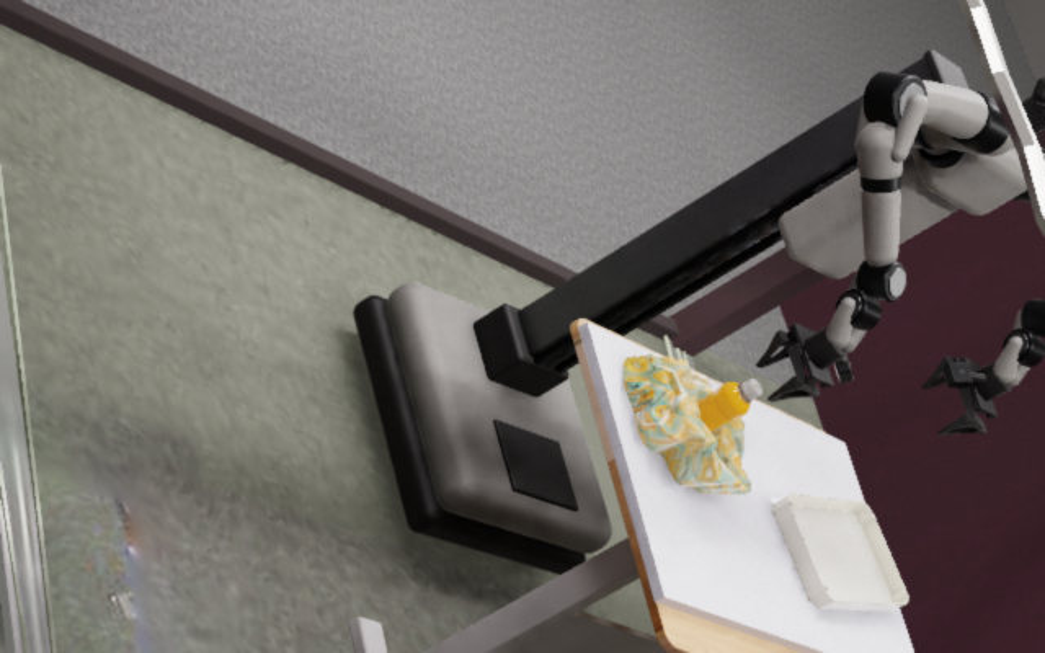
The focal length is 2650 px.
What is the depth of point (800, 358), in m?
4.212
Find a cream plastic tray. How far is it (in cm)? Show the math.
Location: (858, 568)
Edges: (816, 496), (863, 610)
Apparent span = sqrt((863 - 816)^2 + (610 - 496)^2) = 123 px
True span: about 21.3 cm
Depth = focal length * true span / apparent span = 2650 * 21.3 / 123 = 458.9 cm
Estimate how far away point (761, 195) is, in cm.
468.9
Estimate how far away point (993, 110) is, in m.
4.240
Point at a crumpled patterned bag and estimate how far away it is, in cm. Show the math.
Location: (663, 384)
Edges: (628, 357), (746, 494)
Apparent span = sqrt((746 - 628)^2 + (494 - 357)^2) = 181 px
True span: about 29.3 cm
Depth = focal length * true span / apparent span = 2650 * 29.3 / 181 = 429.0 cm
